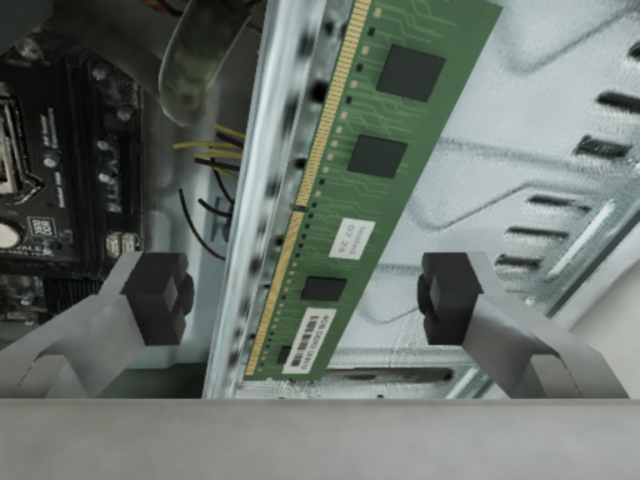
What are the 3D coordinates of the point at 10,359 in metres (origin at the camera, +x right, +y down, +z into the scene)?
(-0.056, 0.022, 0.076)

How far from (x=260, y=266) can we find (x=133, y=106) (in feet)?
0.570

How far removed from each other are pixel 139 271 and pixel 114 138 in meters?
0.181

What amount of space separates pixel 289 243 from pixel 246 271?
14mm

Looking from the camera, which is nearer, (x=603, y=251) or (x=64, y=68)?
(x=603, y=251)

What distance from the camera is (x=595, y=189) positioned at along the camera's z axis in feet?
0.405

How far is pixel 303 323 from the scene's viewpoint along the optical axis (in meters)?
0.135

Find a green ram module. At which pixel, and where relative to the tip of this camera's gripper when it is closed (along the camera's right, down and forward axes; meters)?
(349, 175), offset (0.011, -0.023, -0.009)

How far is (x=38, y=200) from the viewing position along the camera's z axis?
26.1 cm

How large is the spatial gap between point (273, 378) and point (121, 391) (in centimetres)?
29.5

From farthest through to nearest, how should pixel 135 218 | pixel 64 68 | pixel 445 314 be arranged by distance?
pixel 135 218 > pixel 64 68 > pixel 445 314

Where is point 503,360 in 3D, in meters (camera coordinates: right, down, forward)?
(0.040, 0.026, 0.090)

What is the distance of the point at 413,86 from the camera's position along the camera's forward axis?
9.0 cm

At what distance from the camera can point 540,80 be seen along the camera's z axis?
9.8 cm

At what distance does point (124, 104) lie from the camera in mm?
233

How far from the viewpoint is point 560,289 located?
0.154 meters

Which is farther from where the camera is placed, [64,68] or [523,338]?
[64,68]

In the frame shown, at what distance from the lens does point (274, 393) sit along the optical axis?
16.7 centimetres
